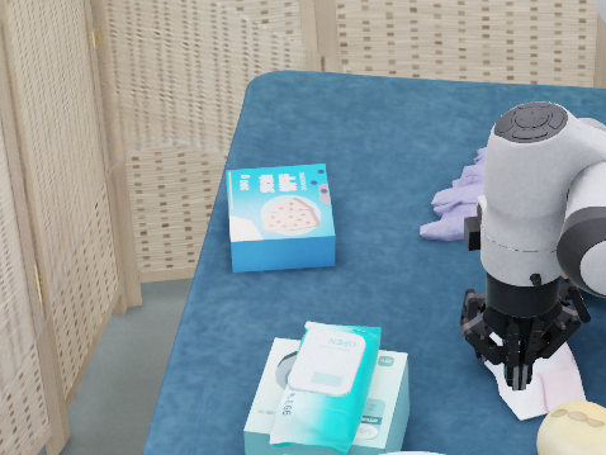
Say which is more distant from the camera: the blue box at (275,233) or the teal wipes pack at (327,415). Answer in a sentence.
The more distant is the blue box.
Find the real distance, not the image one, between the blue box at (275,233) and the teal wipes pack at (327,415). I need it in metres. No need to be exact. Tell me briefly.
Looks like 0.4m.
Is the blue box at (275,233) small enough across to fit a 0.07m opening? True or false?
false
